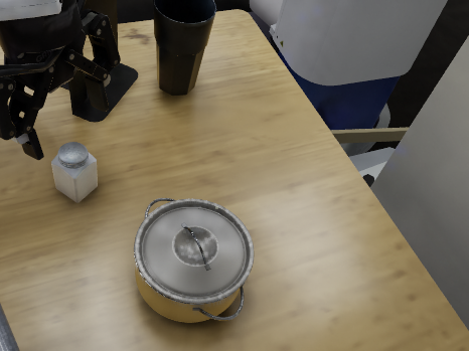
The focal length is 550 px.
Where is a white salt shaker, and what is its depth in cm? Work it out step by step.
Position in the image: (77, 177)
Edges: (54, 178), (97, 177)
Apparent span = √((97 − 54)² + (178 − 177)²) = 43 px
Real span ≈ 4.6 cm
Distance from the camera = focal length × real span / apparent span = 550 × 4.6 / 43 = 58.8 cm
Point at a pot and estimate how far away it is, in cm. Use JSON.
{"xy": [193, 312], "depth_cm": 54.1}
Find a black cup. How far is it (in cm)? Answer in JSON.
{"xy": [178, 69], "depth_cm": 72.2}
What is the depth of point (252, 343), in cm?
56.6
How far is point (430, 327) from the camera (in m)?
0.616
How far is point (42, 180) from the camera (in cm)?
64.1
